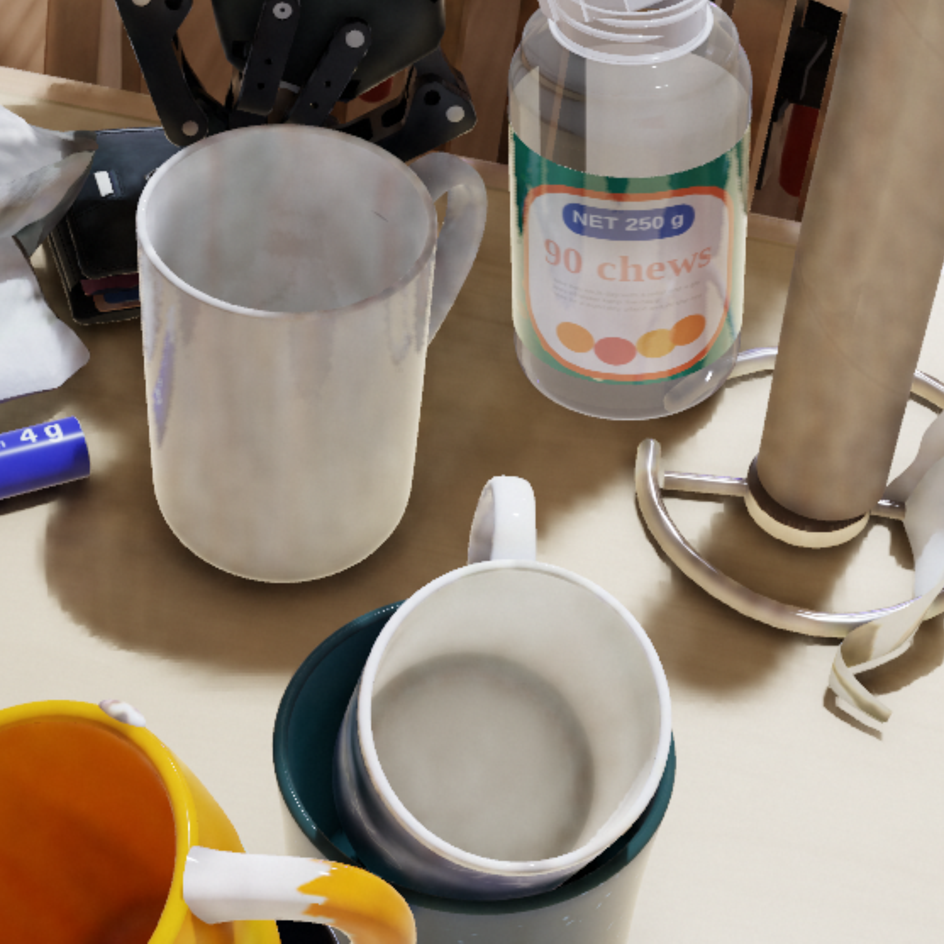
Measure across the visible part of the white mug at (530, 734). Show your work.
Real size ≈ 7.6 cm
Edges: (383, 629), (640, 813)
Apparent size = √((640 - 383)² + (813 - 629)²) = 316 px
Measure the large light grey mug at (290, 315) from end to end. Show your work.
Real size ≈ 14.3 cm
Edges: (238, 575), (328, 129)
Apparent size = √((328 - 238)² + (575 - 129)²) = 455 px
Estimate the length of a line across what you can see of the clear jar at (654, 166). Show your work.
Real size ≈ 7.8 cm
Edges: (510, 166), (749, 166)
Apparent size = 749 - 510 = 239 px
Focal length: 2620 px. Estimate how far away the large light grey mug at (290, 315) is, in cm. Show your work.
Distance from the camera = focal length · real size / apparent size = 2620 · 14.3 / 455 = 82.3 cm
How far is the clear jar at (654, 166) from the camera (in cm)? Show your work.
Distance from the camera = focal length · real size / apparent size = 2620 · 7.8 / 239 = 85.5 cm
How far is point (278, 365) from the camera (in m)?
0.761
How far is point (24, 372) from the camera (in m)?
0.863
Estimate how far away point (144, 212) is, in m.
0.776
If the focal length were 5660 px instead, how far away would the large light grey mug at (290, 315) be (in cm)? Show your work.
Distance from the camera = focal length · real size / apparent size = 5660 · 14.3 / 455 = 177.9 cm
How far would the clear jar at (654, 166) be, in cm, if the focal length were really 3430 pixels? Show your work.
Distance from the camera = focal length · real size / apparent size = 3430 · 7.8 / 239 = 111.9 cm
